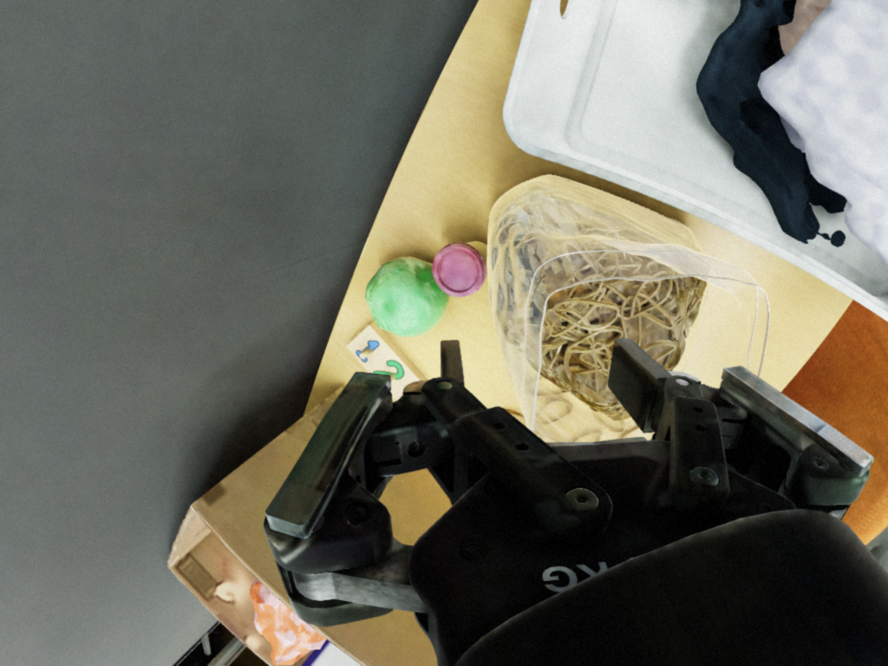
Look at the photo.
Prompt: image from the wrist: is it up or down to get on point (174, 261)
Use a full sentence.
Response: The gripper, to aim squarely at point (174, 261), must move in the image up.

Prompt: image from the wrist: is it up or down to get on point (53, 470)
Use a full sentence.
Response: The gripper, to aim squarely at point (53, 470), must move in the image down.

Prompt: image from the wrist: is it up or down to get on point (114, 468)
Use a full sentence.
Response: The gripper, to aim squarely at point (114, 468), must move in the image down.

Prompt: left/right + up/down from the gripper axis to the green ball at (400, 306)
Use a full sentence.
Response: Aligning the claw with the green ball at (400, 306) in the end effector's frame takes 77 millimetres left and 47 millimetres down.

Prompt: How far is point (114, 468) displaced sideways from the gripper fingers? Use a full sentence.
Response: Seen from the wrist camera, point (114, 468) is offset from the fingertips by 358 millimetres left.

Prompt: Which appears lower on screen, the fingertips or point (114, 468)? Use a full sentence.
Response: In the image, point (114, 468) appears lower than the fingertips.

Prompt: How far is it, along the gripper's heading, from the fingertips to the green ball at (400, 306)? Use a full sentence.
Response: The fingertips would come level with the green ball at (400, 306) after a forward move of 217 millimetres.

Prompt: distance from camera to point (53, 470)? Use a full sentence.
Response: The distance between the lens and point (53, 470) is 237 millimetres.

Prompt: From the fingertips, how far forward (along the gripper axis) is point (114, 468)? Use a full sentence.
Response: The gripper's remaining advance to be level with point (114, 468) is 93 millimetres.

